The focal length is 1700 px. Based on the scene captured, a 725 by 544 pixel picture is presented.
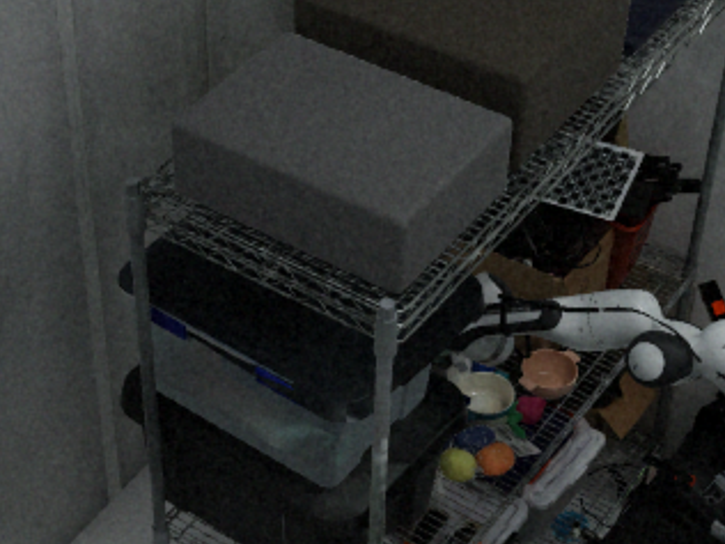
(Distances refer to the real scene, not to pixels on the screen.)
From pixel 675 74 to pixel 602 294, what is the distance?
32.99 inches

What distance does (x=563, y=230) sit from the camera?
3.83m

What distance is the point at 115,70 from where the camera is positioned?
3644mm

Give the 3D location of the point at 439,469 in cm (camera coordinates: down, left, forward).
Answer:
(40.1, -15.6, 346.4)

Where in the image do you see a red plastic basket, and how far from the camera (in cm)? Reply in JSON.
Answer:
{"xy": [625, 253], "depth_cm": 383.3}

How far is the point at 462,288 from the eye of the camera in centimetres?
306.8

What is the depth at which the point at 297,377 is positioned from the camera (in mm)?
2874

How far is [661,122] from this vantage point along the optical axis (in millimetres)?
3921

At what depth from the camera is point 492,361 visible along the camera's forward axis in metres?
3.35

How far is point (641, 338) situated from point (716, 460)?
1.814ft

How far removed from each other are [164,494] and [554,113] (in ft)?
3.50

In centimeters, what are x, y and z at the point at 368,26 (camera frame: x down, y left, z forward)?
(-41.3, -0.9, 287.0)

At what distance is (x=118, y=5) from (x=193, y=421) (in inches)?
37.27

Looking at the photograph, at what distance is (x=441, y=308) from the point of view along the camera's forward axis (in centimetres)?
302.4

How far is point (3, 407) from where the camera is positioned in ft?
12.30
